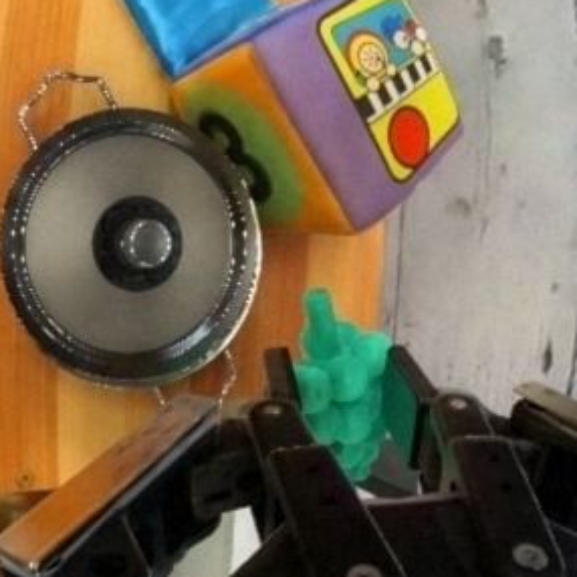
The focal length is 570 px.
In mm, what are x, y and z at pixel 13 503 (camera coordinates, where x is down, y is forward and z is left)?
(125, 289, 158)

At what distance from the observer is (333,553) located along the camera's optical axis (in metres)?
0.075

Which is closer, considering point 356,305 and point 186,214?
point 186,214

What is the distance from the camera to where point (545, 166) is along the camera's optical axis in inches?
9.01

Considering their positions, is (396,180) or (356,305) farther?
(356,305)

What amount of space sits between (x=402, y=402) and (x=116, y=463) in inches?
3.19

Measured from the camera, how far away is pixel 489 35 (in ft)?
0.820

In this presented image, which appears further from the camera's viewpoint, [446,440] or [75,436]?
[75,436]

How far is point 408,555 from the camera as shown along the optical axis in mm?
82

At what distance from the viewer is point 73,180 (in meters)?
0.183

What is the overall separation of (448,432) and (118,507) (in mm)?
68

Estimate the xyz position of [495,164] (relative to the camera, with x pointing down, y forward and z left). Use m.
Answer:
(-0.057, 0.251, -0.096)

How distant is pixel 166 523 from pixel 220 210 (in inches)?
5.20

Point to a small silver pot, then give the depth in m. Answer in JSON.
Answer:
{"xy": [73, 372], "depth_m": 0.188}

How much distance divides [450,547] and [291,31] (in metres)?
0.157

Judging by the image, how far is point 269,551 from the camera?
0.084m

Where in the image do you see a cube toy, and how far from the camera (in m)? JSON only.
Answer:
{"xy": [339, 142], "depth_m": 0.190}

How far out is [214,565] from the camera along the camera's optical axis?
296 mm

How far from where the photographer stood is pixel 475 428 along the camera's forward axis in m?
0.116
